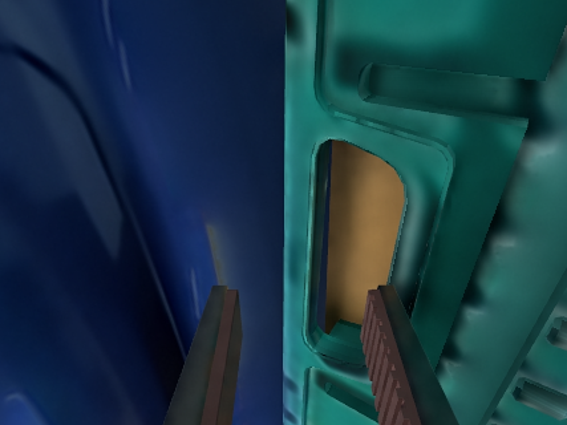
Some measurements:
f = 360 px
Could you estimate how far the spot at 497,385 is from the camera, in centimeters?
11.4
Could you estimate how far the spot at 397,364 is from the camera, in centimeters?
7.7
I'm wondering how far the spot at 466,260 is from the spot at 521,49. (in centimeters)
5.0
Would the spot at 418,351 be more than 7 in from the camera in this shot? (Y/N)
N
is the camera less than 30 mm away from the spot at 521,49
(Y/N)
N
